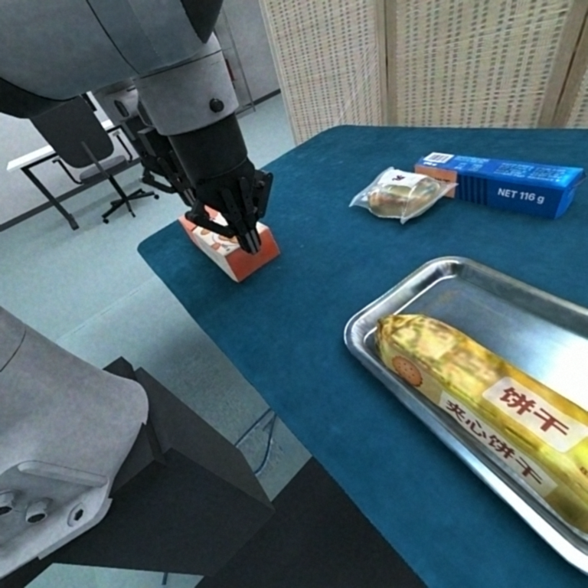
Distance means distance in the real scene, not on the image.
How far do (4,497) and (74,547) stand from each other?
114 mm

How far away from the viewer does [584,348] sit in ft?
0.838

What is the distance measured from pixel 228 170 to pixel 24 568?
397 mm

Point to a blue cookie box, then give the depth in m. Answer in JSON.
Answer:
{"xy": [522, 190], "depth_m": 0.384}

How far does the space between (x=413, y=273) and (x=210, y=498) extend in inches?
15.57

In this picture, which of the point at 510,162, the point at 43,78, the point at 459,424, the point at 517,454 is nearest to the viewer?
the point at 43,78

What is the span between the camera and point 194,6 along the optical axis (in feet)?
0.541

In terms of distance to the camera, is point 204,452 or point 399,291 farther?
point 204,452

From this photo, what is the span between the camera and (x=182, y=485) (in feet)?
1.115

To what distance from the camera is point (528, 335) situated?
10.90 inches

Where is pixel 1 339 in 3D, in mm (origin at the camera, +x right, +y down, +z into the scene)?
(-217, 34, 213)

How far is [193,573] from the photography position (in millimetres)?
450

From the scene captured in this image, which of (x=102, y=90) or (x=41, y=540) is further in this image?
(x=102, y=90)

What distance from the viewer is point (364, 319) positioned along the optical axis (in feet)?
1.072

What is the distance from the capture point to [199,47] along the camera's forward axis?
191 mm

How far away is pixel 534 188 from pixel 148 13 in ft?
1.466

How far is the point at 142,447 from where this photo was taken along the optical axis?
0.285 metres

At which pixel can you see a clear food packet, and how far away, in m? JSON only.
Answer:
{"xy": [413, 195], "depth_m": 0.427}

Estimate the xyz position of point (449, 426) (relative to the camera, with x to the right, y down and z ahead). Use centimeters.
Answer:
(12.9, 11.0, 24.0)

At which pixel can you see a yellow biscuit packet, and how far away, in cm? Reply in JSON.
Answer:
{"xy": [440, 366], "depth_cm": 23.0}
